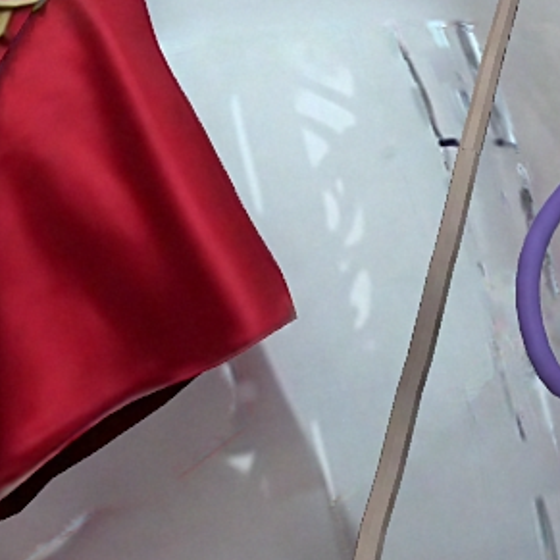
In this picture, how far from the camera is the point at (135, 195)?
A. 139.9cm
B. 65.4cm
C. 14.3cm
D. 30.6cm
D
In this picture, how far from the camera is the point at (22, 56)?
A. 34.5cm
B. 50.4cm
A
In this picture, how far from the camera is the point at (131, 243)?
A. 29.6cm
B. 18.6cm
A
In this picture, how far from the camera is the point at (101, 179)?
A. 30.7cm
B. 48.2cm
A
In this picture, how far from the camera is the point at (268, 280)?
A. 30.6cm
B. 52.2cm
A
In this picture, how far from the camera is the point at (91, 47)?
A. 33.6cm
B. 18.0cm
A
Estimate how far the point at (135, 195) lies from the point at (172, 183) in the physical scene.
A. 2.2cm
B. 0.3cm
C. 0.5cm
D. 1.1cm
A
